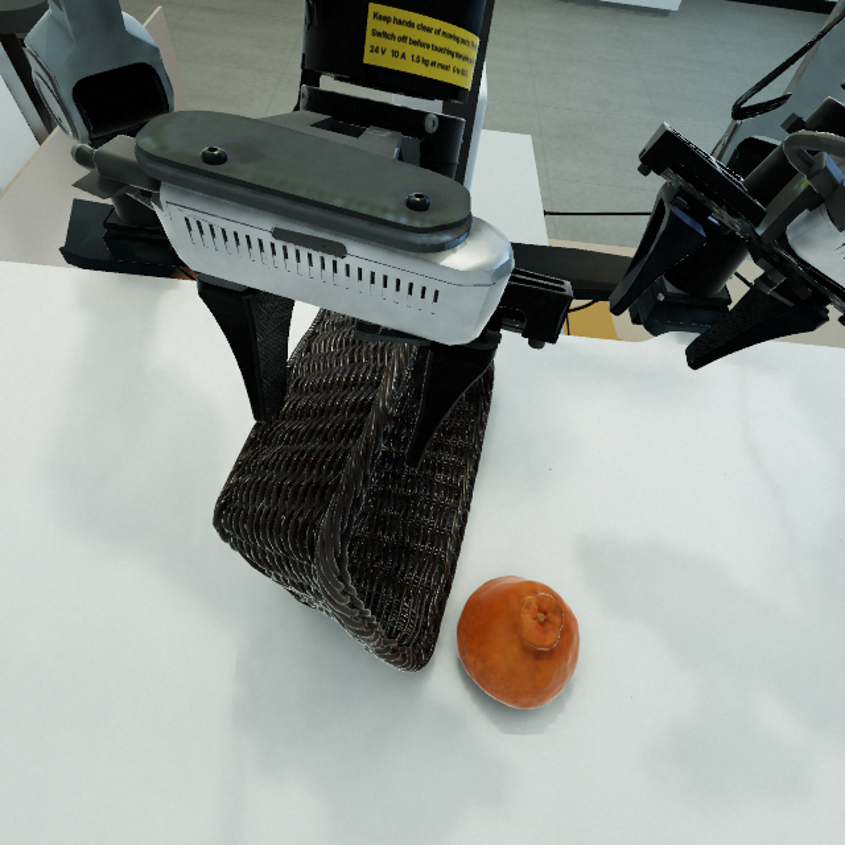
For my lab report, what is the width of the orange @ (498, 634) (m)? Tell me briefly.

roughly 0.088 metres

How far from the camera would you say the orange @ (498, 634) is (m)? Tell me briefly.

Roughly 0.345 metres.

